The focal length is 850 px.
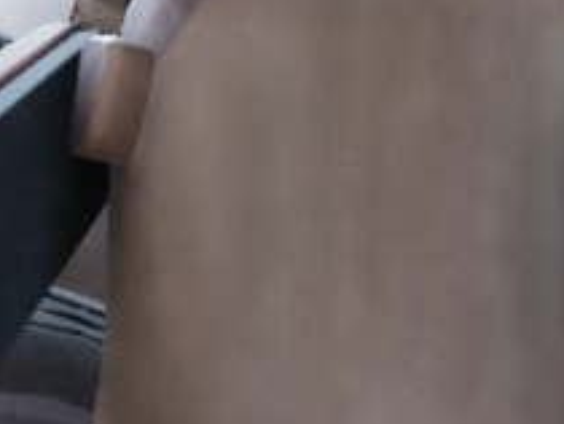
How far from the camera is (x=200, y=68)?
8.1cm

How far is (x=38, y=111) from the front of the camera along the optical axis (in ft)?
0.270

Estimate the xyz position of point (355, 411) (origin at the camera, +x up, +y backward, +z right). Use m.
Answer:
(-0.015, -0.067, 0.006)

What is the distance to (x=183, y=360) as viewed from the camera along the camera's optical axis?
0.241 ft

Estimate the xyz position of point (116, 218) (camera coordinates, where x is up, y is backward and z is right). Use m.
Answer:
(-0.001, -0.090, -0.017)

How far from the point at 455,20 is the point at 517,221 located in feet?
0.063

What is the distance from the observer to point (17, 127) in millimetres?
78

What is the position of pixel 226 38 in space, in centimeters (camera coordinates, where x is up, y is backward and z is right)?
(1.6, -7.9, -0.5)

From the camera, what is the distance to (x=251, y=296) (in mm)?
72

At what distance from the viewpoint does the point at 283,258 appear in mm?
72

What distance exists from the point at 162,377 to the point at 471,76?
0.124ft

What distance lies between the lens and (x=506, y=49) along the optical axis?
0.255 feet

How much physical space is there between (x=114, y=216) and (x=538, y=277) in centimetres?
4.4

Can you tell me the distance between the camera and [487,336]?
0.228ft

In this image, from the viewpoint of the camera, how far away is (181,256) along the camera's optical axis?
0.077 m
